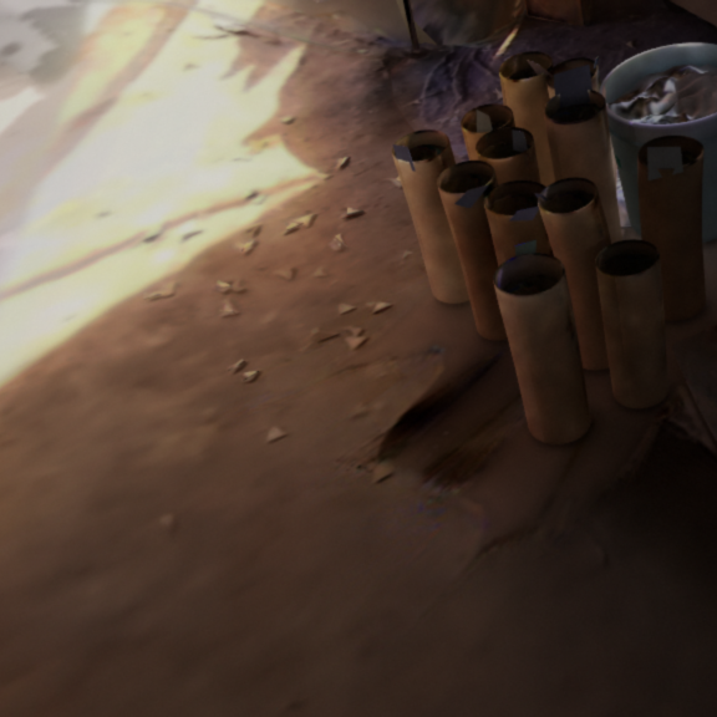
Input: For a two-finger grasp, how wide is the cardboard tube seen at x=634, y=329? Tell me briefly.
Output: 0.12 metres, roughly.
